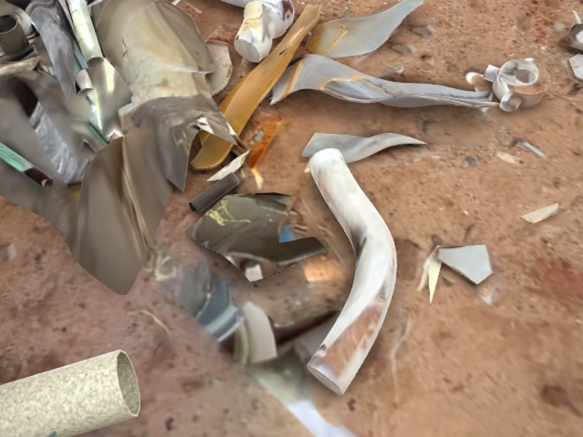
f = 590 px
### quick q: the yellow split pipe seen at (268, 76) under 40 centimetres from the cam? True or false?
False.

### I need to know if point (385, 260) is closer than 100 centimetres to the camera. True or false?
True.

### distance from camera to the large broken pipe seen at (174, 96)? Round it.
73 centimetres.

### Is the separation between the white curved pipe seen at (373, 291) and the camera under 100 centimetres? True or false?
True.

